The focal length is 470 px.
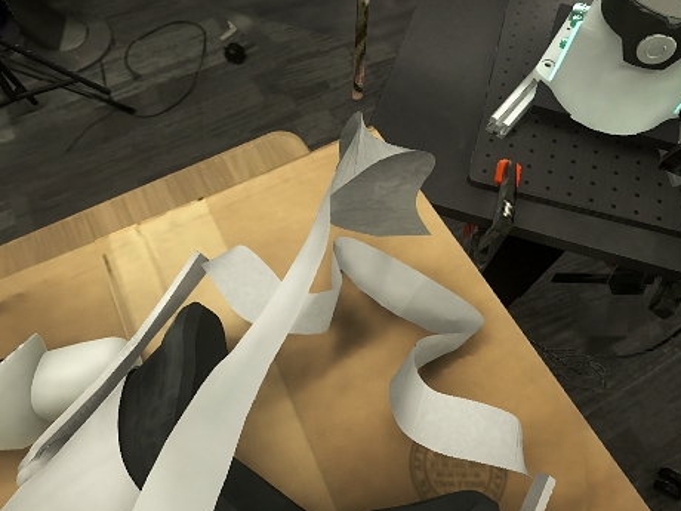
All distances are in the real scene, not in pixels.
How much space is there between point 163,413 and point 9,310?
183 mm

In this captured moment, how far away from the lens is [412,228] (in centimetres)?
24.0

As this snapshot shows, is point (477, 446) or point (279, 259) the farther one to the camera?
point (279, 259)

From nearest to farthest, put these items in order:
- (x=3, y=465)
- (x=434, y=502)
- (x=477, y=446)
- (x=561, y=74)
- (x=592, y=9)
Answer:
1. (x=477, y=446)
2. (x=434, y=502)
3. (x=3, y=465)
4. (x=592, y=9)
5. (x=561, y=74)

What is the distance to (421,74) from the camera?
675 mm

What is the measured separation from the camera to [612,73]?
1.718 ft

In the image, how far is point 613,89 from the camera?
533 mm

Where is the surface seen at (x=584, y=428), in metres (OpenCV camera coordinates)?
(0.134, 0.096, 0.263)

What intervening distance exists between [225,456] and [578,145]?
1.992 ft

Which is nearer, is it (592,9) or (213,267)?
(213,267)

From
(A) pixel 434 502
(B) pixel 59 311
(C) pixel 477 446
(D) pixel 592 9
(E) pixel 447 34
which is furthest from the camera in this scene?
(E) pixel 447 34

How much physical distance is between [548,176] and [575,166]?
0.039 metres

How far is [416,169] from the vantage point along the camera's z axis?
0.655 feet

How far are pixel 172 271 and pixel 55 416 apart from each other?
0.102 metres

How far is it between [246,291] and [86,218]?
484 millimetres

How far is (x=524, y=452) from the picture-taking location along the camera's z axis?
10.11 inches

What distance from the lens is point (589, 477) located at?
0.827ft

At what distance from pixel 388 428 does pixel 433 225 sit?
0.133m

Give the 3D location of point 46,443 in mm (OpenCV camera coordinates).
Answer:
(-117, 75, 184)

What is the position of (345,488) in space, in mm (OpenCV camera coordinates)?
(3, 123, 248)

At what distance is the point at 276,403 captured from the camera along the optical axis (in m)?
0.266

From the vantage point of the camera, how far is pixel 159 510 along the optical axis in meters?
0.136

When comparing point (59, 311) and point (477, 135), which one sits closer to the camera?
point (59, 311)
